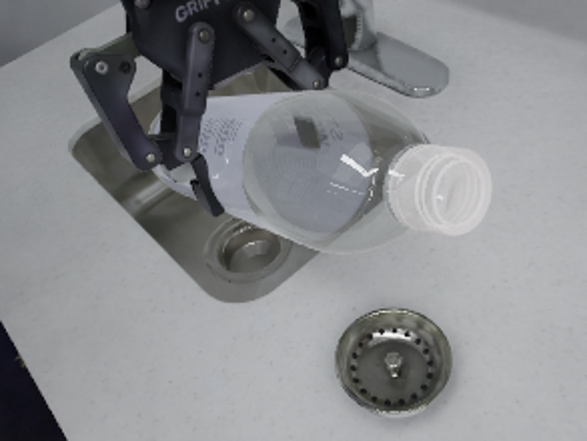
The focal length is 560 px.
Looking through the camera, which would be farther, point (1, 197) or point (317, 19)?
point (1, 197)

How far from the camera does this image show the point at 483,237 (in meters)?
0.46

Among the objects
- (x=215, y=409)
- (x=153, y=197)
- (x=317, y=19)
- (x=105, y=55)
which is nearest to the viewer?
(x=105, y=55)

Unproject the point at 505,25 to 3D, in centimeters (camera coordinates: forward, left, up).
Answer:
(65.8, -24.8, 22.8)

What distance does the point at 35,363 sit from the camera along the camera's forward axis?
1.555 ft

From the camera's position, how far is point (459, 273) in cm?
44.5

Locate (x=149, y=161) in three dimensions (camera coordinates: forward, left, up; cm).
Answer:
(27.9, 7.1, 2.9)

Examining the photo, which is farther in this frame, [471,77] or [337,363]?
[471,77]

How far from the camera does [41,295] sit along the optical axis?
0.53m

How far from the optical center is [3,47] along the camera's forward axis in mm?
1225

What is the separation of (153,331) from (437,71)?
1.301 ft

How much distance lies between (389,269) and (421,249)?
0.03m

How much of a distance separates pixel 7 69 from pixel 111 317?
21.30 inches

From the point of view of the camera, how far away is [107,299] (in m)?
0.51

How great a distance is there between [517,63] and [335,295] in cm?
34.5

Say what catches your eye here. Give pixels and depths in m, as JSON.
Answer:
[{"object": "water bottle", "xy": [277, 147], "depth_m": 0.231}, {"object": "sink drain strainer", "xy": [403, 353], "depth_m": 0.404}]

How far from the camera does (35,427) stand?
1.27 m

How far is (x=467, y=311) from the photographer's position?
42.1 centimetres
